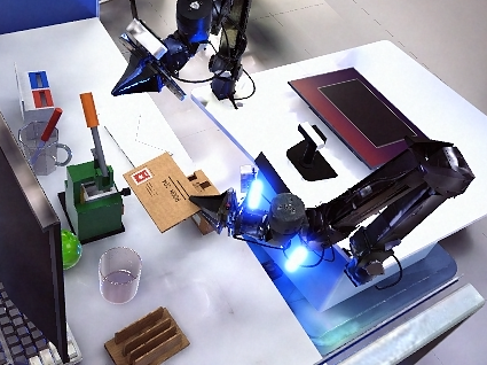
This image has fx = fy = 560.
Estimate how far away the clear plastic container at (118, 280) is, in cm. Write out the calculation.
Actual span ~ 10.8 cm
Opposite edges: (120, 247), (120, 304)
Span in the image = 304 - 247 = 57 px
Depth = focal length * actual span / span in the image = 560 * 10.8 / 57 = 106.1 cm
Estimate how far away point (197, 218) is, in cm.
119.4
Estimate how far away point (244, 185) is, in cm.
108.6
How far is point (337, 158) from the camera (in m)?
1.43
